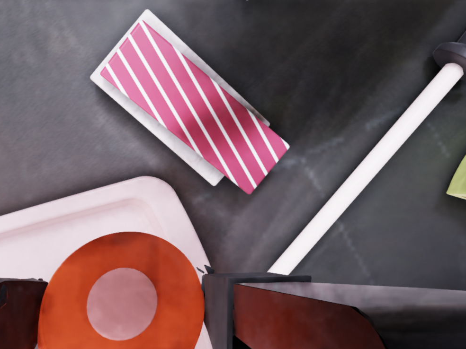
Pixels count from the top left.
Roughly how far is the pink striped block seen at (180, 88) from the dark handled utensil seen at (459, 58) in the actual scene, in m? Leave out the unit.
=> 0.119
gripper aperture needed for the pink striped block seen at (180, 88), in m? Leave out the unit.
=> 0.035
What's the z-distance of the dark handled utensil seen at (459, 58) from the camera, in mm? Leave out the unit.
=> 186
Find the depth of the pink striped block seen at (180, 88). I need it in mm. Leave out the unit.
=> 172
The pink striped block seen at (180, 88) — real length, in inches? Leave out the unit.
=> 3.1
